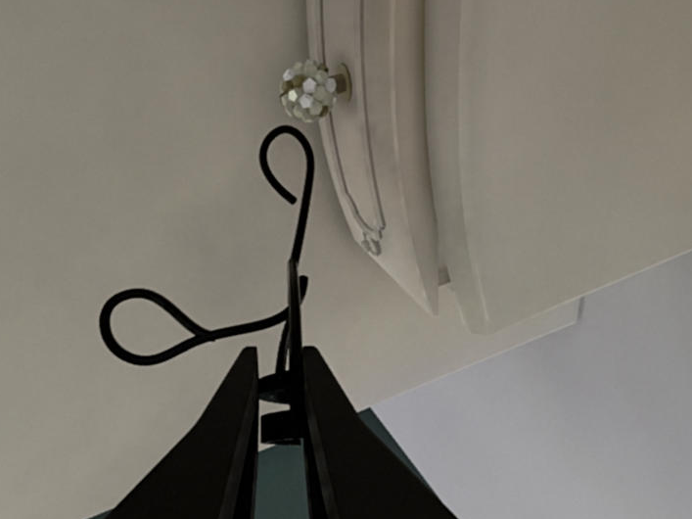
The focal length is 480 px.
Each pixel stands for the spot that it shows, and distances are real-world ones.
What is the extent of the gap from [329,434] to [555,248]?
14.0 cm

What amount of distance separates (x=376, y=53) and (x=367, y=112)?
0.02 metres

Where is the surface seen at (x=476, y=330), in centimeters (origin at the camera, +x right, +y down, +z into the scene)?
(5.0, 2.8, 19.2)

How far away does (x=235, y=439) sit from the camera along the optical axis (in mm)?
70

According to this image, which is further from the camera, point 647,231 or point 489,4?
point 647,231

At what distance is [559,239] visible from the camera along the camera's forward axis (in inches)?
7.27

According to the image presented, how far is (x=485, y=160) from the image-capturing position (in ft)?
0.51

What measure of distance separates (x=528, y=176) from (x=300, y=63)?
0.292 feet

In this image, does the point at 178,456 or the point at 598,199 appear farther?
the point at 598,199

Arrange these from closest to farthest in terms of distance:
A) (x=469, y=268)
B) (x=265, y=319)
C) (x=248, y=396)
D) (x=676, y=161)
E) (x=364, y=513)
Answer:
(x=364, y=513) < (x=248, y=396) < (x=265, y=319) < (x=469, y=268) < (x=676, y=161)

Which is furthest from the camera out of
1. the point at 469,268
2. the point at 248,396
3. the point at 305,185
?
the point at 469,268

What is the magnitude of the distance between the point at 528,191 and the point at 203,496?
14.5 centimetres

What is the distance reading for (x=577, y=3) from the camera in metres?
0.15

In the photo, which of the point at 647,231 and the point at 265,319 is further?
the point at 647,231

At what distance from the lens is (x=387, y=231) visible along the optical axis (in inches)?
7.81

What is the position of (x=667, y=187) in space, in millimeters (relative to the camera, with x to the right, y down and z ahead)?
(123, -27, 203)

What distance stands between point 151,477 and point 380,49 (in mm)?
140

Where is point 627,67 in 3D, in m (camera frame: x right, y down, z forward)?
(0.089, -0.061, 0.169)

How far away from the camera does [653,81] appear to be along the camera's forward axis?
17.7 cm

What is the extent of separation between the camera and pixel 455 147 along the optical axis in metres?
0.15

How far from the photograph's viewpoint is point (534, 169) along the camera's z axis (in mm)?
166

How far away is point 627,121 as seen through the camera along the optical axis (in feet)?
0.59

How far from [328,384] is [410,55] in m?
0.11
